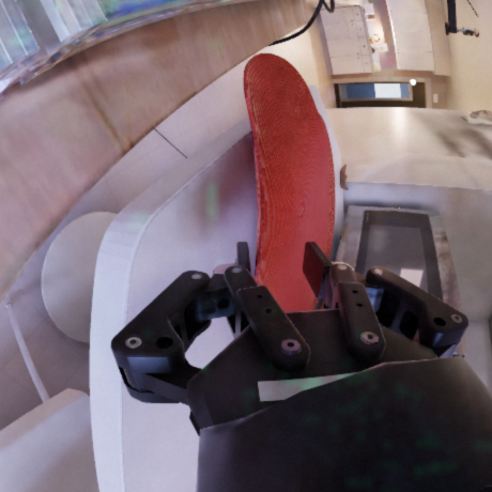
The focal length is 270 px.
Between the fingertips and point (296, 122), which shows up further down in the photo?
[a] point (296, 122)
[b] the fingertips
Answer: b
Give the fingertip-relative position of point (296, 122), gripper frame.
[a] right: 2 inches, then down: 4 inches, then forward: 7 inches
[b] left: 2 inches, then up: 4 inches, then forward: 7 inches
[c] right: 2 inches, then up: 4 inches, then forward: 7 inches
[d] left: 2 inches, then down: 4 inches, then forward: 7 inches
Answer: c
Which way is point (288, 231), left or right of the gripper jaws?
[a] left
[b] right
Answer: b
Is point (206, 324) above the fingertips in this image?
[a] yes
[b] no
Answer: b
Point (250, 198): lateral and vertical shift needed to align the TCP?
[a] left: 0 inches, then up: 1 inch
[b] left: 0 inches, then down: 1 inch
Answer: a
